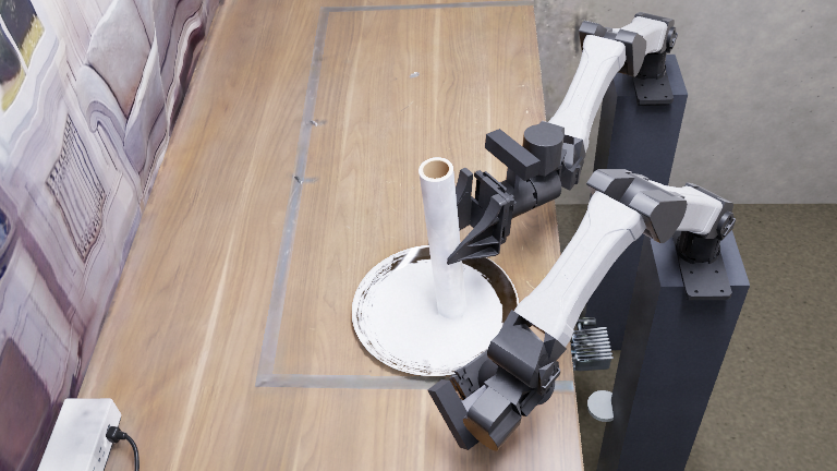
> From where this photo was taken, how far away is the white cylindrical roll at [444, 184] (millimetres)?
1108 mm
> The white cylindrical roll at [444, 184] — how wide is it in reality (millimetres)?
45 mm
> Tell me the distance between the white power outlet box at [89, 450] and the white cylindrical roll at [444, 184]. Answer in millimetres.
599 mm
